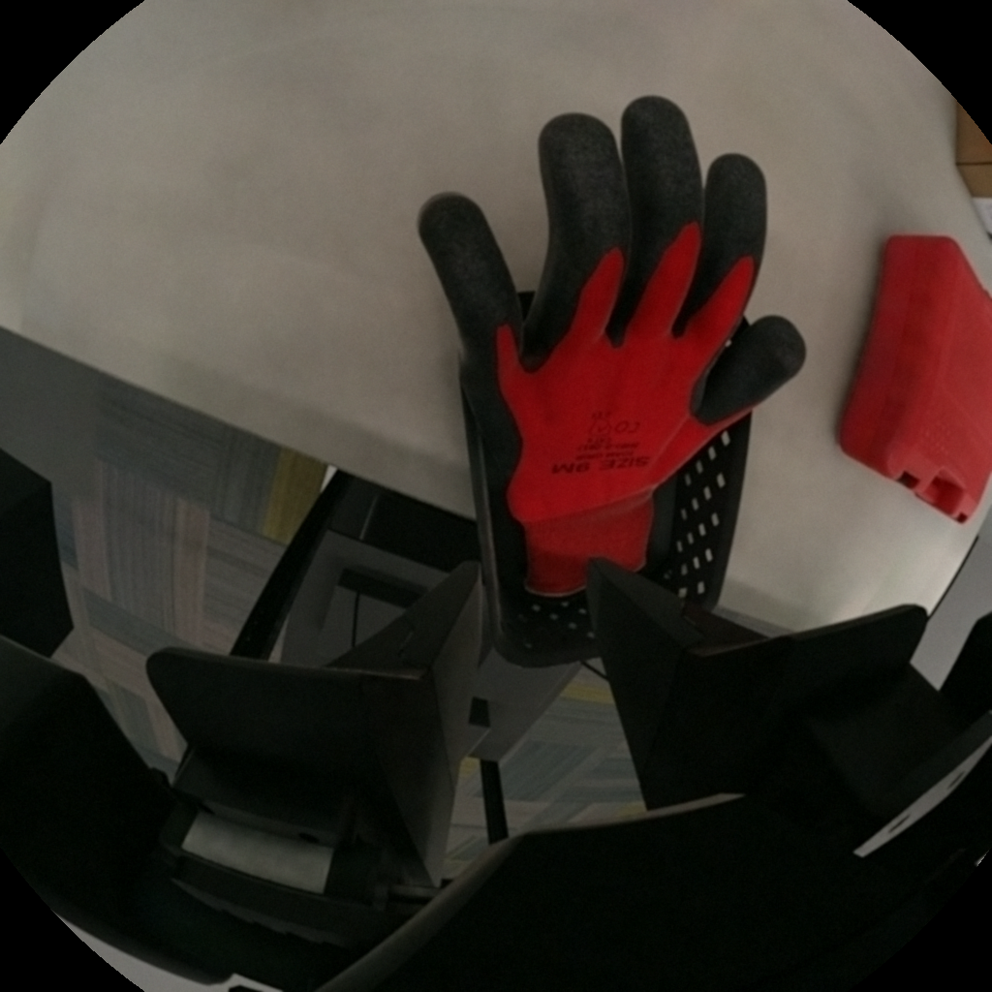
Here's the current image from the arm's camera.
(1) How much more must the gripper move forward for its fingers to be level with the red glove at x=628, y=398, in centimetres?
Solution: 6.0 cm
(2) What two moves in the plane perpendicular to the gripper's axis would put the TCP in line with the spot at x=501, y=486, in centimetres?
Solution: left 0.6 cm and down 1.7 cm
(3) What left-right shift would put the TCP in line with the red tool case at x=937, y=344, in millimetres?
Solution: right 298 mm
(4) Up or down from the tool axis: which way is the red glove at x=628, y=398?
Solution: up
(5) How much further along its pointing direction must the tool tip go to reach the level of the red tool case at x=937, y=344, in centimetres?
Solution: 9.0 cm
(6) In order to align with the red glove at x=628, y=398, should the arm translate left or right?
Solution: right
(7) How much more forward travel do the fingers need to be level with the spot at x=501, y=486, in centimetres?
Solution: 13.4 cm
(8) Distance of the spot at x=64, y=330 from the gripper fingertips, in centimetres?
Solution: 33.6 cm
